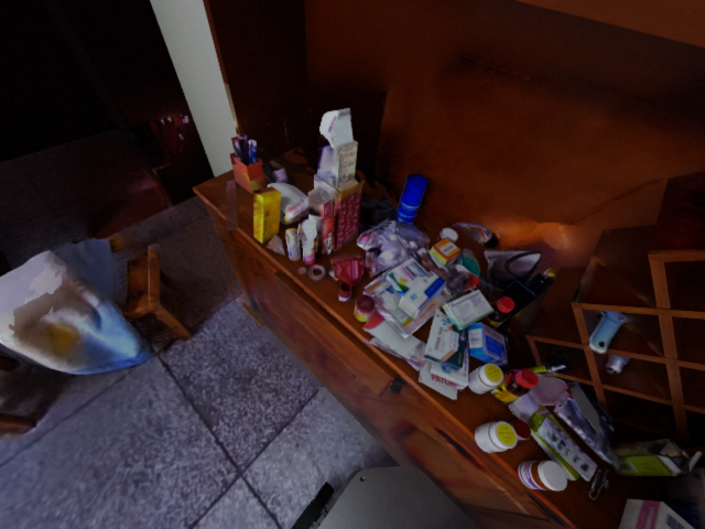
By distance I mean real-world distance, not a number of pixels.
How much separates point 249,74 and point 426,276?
70.2 centimetres

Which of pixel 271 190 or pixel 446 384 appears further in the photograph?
pixel 271 190

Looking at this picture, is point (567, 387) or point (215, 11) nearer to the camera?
point (567, 387)

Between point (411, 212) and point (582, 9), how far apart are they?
1.497ft

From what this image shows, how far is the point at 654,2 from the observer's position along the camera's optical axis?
234mm

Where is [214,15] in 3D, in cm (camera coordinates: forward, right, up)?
(60.9, -30.5, 54.7)

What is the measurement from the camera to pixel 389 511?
0.796m

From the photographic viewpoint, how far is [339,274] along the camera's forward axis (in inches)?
25.79

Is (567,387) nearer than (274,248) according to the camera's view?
Yes

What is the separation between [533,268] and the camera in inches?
22.93

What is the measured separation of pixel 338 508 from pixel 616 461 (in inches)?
27.15

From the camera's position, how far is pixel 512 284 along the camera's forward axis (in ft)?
1.871

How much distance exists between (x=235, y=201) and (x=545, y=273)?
31.43 inches

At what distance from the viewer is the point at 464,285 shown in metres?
0.605

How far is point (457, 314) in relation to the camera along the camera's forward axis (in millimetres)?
551

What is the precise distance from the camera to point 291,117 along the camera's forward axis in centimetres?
91.8

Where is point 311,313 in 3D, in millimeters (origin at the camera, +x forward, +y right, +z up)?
(686, -103, -122)
